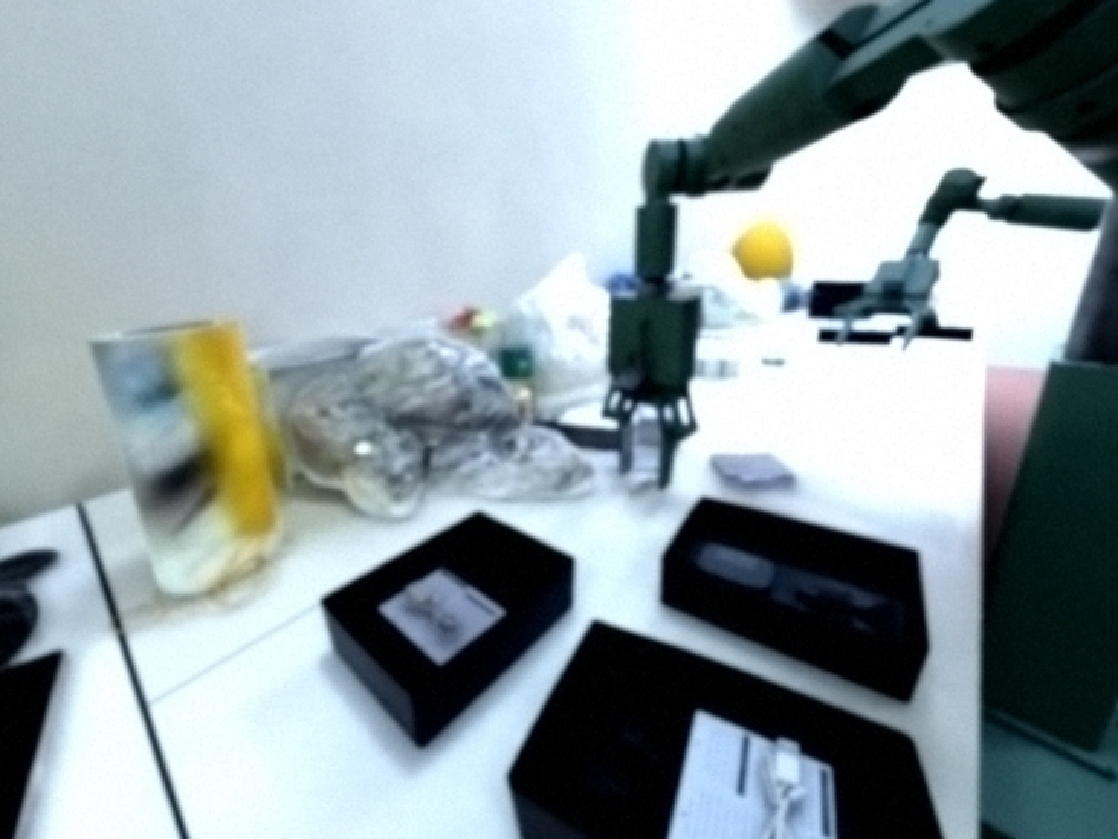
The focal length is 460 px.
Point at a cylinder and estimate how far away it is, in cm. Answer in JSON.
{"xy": [182, 463], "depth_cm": 40.9}
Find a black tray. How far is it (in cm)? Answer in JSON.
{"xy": [794, 576], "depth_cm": 41.3}
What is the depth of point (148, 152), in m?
0.621
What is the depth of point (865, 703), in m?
0.302
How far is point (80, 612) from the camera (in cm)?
42.6
